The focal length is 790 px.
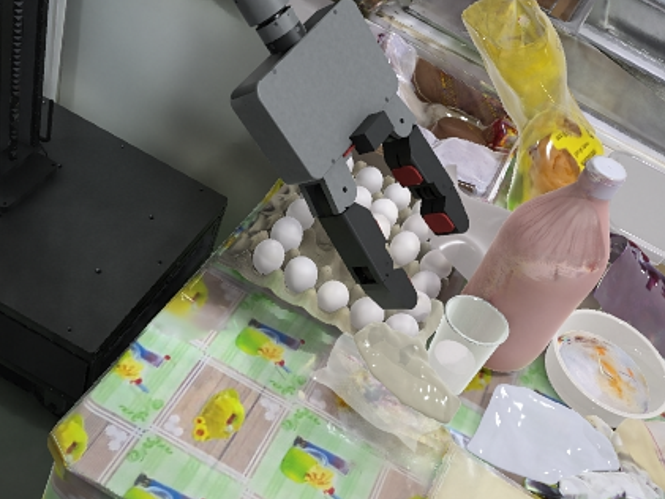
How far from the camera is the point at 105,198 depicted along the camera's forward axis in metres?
1.599

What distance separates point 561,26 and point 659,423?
66.2 cm

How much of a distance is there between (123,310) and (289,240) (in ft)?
1.686

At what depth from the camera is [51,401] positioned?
159.9 centimetres

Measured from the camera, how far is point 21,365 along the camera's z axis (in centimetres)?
144.6

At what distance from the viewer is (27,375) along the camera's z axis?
1.464m

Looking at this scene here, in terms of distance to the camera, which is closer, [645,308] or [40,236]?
[645,308]

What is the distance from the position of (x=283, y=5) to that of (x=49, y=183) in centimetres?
96.8

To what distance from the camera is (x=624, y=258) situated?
1.090m

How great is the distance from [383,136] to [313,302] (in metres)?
0.269

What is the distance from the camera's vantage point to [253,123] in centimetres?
76.9

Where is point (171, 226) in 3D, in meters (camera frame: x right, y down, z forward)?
(-0.328, -0.046, 1.605)

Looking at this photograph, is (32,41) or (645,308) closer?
(645,308)

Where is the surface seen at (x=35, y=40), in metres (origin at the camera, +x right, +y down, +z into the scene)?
(-0.518, -0.364, 1.392)

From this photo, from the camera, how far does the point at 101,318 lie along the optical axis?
4.583 feet

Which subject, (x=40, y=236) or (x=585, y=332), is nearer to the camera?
(x=585, y=332)

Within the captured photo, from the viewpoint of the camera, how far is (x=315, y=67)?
789mm
